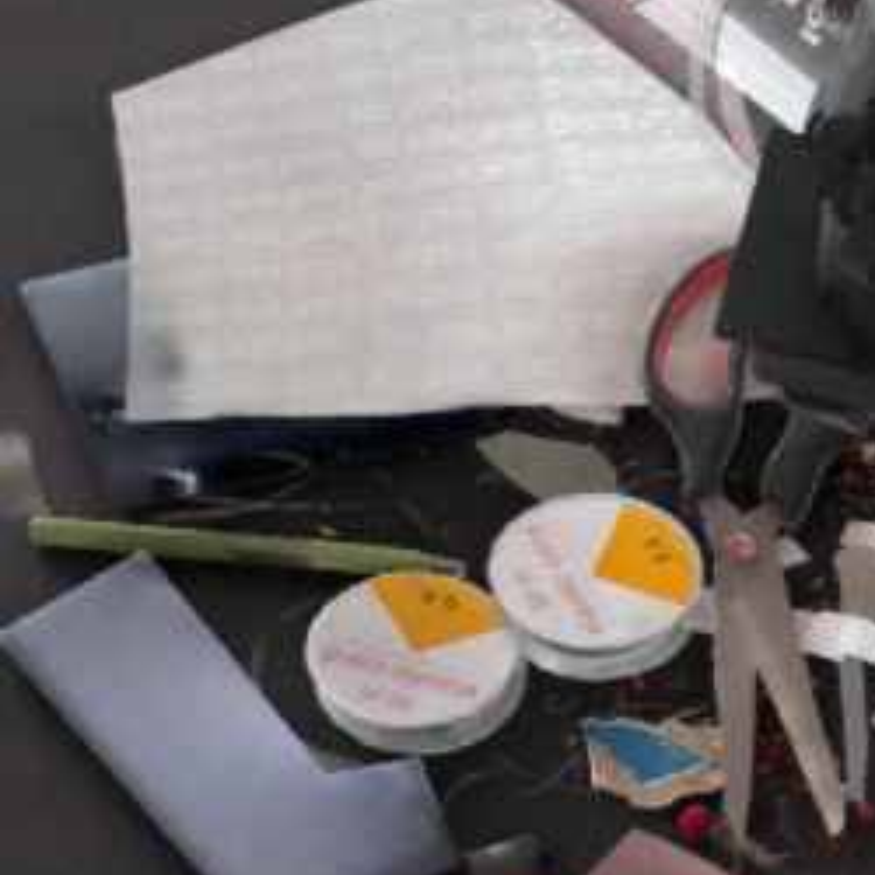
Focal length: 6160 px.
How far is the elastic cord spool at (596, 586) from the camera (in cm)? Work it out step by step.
Actual size ≈ 6.3 cm
Edges: (490, 586), (699, 586)
Size in pixels = 699 - 490 = 209 px
Distance = focal length × actual size / size in pixels = 6160 × 6.3 / 209 = 185.7 cm
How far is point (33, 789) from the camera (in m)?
1.811
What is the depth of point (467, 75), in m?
2.010
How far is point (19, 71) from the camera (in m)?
2.028
